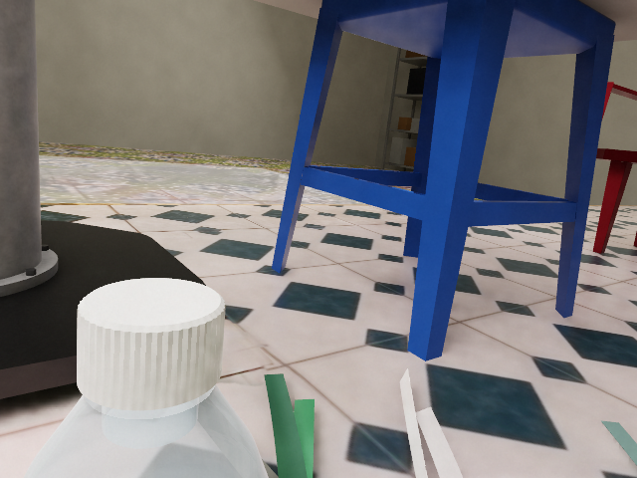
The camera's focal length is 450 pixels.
What depth does the camera see pixel x=209, y=335 at? [m]

0.100 meters

What is the distance between the camera and pixel x=500, y=355? [m]

0.583 meters

From where this photo was taken, how far away is the cut green strip at x=293, y=468? [m]

0.316 meters

Find the depth of pixel x=28, y=369. [m]

0.367 meters

How far does pixel x=263, y=271 lie from the point of view of this shot? [m]

0.816 meters

How far is pixel x=485, y=371 from where the picture was taken? [m]

0.534 meters

Tell me the distance from the camera to pixel x=126, y=239. [m]

0.740 meters

